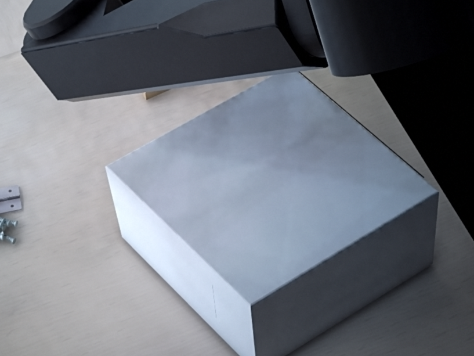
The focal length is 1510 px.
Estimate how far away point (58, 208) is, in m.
1.653
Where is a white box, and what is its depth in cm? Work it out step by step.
Position in the image: (272, 171)
Opposite edges: (164, 280), (383, 143)
Size in pixels = sqrt((383 - 164)**2 + (280 - 143)**2) = 258 px
True size ~ 26.5 cm
Distance = focal length * true size / size in pixels = 1510 * 26.5 / 258 = 155.1 cm
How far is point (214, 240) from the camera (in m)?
1.452
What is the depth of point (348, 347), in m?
1.520
